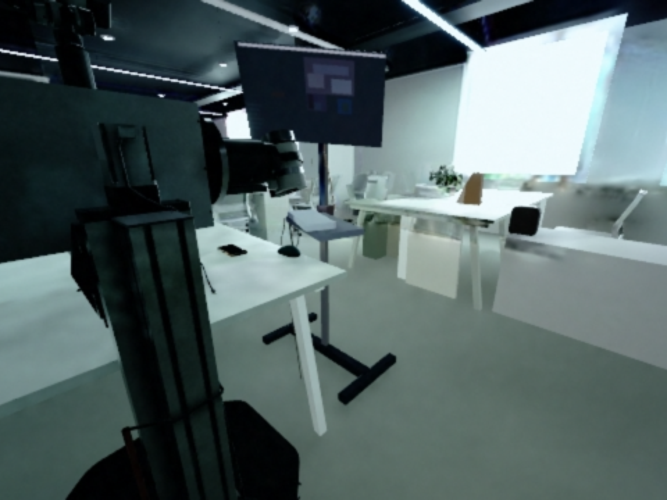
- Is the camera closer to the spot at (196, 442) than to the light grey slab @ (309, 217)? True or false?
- True
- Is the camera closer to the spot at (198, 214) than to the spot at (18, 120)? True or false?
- False
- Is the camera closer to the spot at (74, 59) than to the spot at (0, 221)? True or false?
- False
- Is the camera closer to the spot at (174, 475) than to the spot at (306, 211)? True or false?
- True
